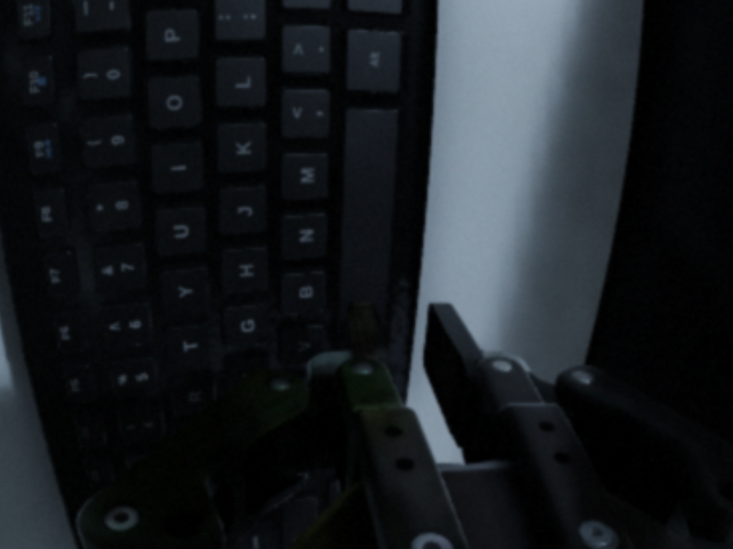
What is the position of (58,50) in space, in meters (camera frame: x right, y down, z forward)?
(-0.080, -0.063, 0.138)

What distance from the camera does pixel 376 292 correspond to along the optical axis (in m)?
0.198

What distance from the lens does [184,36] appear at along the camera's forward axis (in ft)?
0.483

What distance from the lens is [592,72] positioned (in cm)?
21.2

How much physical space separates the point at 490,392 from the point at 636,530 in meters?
0.044

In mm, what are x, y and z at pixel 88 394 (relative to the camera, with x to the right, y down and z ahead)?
(-89, 37, 172)

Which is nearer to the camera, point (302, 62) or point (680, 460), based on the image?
point (680, 460)

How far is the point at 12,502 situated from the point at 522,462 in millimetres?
212

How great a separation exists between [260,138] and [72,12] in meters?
0.065

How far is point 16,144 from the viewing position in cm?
14.2

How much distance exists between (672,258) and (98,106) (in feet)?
0.750

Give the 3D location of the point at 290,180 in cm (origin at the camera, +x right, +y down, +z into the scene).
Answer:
(-2.2, -2.8, 17.3)

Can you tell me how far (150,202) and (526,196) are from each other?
137 mm

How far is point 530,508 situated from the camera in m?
0.090

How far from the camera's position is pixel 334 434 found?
0.404 ft

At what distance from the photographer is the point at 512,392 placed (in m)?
0.120

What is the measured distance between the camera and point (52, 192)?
14.8cm

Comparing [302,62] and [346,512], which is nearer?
[346,512]

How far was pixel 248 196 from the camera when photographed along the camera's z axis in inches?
6.70
